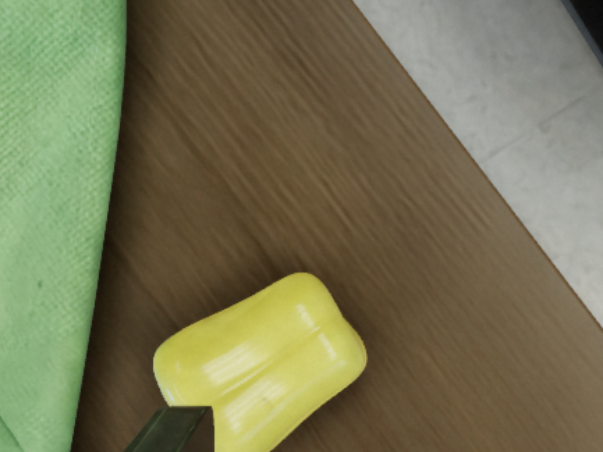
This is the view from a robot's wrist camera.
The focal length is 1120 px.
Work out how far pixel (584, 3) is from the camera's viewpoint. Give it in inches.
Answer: 38.9
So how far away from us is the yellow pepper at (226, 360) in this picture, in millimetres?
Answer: 317
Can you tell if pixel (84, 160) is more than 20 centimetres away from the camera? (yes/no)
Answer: yes
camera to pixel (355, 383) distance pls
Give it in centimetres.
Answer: 35.5
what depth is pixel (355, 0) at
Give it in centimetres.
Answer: 105.0
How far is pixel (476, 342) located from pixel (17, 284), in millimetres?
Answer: 145
